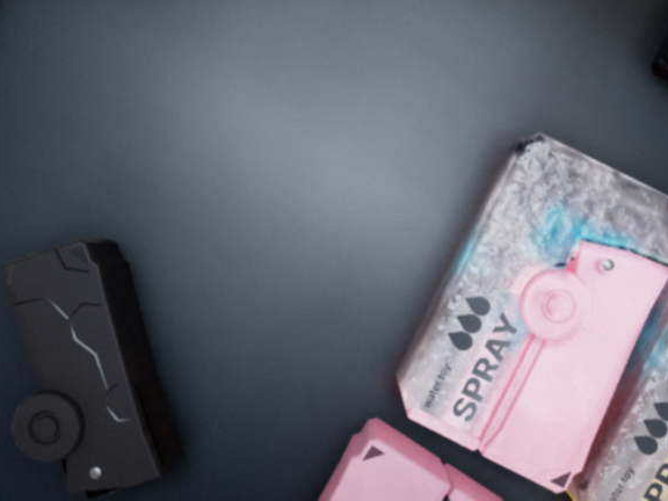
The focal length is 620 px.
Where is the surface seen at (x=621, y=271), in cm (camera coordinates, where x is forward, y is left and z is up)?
(17.1, -8.2, -0.6)

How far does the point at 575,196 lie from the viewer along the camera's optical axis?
173 mm

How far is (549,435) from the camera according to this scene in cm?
17.2

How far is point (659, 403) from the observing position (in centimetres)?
17.2

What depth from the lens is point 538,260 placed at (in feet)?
0.569

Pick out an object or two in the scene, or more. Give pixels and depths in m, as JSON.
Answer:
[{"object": "pink grey block", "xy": [554, 370], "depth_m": 0.172}]

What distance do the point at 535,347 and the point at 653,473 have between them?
0.049 meters

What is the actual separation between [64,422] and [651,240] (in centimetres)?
17.5

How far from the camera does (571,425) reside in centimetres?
17.2

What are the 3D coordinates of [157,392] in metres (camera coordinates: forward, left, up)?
(0.195, 0.055, -0.044)

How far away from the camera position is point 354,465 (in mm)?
176

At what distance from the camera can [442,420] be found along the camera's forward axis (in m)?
0.175

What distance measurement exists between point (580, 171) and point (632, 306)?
0.136 ft

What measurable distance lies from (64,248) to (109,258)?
0.048ft

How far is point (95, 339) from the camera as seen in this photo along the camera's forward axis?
0.179 meters
